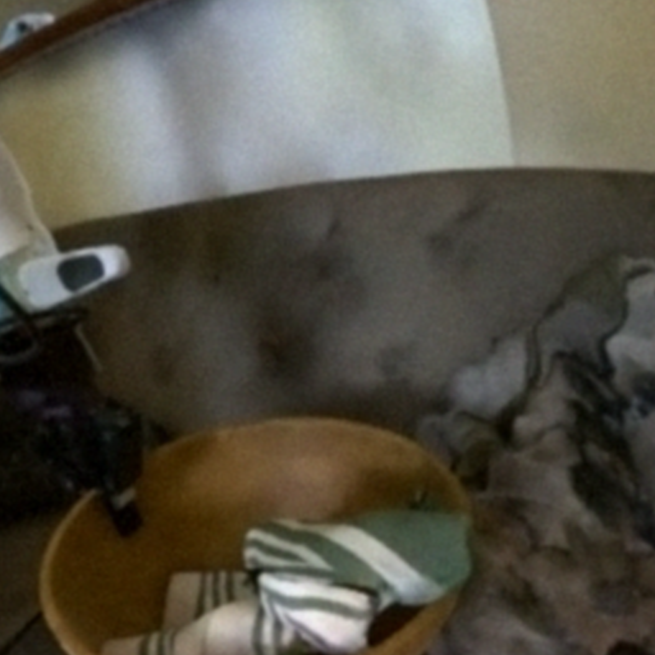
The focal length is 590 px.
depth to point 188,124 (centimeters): 86.1
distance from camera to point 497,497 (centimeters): 44.4
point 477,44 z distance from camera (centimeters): 68.8
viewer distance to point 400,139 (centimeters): 77.0
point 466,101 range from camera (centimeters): 72.1
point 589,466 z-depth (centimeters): 41.8
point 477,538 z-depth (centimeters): 42.5
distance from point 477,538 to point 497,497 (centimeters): 3.8
